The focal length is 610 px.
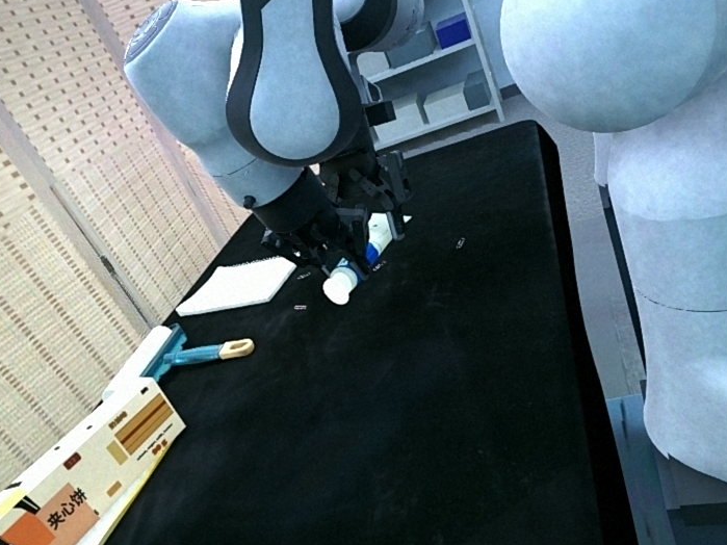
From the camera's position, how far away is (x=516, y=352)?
65.9 centimetres

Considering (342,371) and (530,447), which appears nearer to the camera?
(530,447)

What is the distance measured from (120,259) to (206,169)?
2.679 ft

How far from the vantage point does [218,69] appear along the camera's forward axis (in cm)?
50.1

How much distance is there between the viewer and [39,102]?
122.0 cm

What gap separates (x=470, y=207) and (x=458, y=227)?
0.217 feet

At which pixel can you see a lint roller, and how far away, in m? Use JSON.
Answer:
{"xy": [156, 362], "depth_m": 0.941}

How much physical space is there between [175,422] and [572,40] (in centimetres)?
68.7

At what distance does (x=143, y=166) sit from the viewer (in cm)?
150.1

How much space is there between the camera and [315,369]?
0.791m

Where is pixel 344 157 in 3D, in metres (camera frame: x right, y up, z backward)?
(-0.023, 0.139, -0.735)

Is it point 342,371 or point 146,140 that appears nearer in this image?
point 342,371

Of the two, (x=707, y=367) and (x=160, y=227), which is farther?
(x=160, y=227)

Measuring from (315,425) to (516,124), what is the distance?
879mm

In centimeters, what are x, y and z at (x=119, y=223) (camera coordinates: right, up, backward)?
(-53.3, 10.8, -133.2)

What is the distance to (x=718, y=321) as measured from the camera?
370mm

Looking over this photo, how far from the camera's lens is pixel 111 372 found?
49.48 inches

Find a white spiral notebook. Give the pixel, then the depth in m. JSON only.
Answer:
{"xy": [254, 282], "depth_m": 1.111}

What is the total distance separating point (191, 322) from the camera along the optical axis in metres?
1.084
